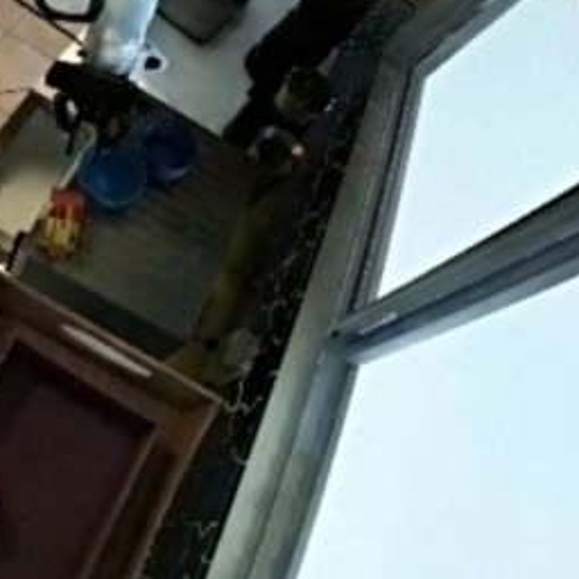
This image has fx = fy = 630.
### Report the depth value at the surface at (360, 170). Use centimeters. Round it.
Maybe 124 centimeters.

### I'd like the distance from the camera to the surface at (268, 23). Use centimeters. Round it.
I'd estimate 177 centimeters.

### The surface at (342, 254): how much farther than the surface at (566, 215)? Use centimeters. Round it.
The surface at (342, 254) sits 47 centimeters further back.

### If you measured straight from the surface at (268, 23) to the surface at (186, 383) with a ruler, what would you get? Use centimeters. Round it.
Approximately 131 centimeters.

